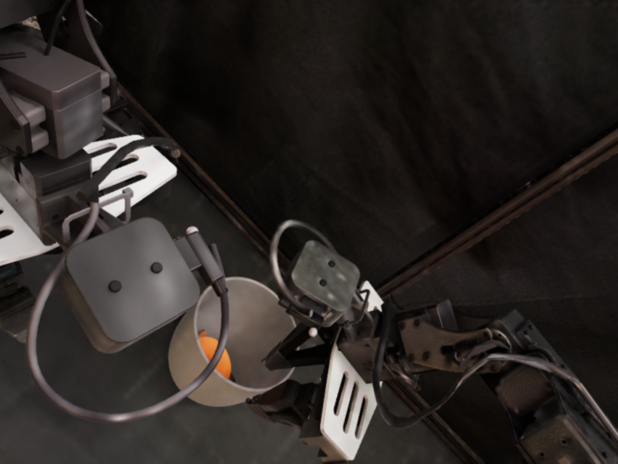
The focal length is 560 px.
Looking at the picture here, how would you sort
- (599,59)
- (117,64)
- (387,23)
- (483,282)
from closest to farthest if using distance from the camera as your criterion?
(599,59) → (387,23) → (483,282) → (117,64)

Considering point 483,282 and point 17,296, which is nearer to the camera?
point 17,296

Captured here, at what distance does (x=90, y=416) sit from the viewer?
239 millimetres

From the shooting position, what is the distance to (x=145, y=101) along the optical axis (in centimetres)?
80.6

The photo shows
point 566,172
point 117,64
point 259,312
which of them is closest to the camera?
point 566,172

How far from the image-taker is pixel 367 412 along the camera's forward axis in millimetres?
434

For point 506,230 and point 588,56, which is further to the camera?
point 506,230

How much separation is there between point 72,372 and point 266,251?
0.310 meters

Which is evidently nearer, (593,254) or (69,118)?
(69,118)

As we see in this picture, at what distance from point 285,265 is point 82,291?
21.86 inches

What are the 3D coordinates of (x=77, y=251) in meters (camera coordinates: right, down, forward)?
(-0.096, 0.008, 0.238)

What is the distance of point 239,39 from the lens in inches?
26.76

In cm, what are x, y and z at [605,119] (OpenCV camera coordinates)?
(28.9, -10.9, 53.9)

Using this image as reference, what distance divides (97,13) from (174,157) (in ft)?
1.688

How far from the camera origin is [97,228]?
0.824 feet

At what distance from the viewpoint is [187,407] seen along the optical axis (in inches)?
24.22

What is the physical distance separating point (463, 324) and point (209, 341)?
0.304 meters

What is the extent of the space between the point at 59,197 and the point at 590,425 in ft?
1.067

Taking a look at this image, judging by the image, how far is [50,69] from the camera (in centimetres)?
23.9

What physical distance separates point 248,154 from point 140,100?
185mm

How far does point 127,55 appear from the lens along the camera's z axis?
767mm

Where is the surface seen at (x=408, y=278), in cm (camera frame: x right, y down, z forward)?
(12.6, 5.9, 70.6)

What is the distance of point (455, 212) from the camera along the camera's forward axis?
2.265ft
